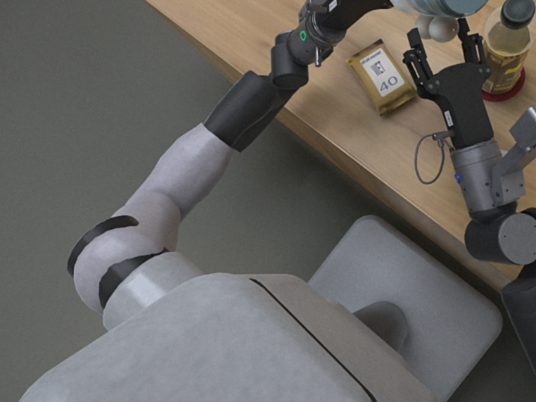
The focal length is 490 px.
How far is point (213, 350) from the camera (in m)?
0.231
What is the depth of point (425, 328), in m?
1.297
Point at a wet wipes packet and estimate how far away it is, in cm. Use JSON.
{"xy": [390, 76], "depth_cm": 86.7}
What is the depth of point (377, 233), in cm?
137.3
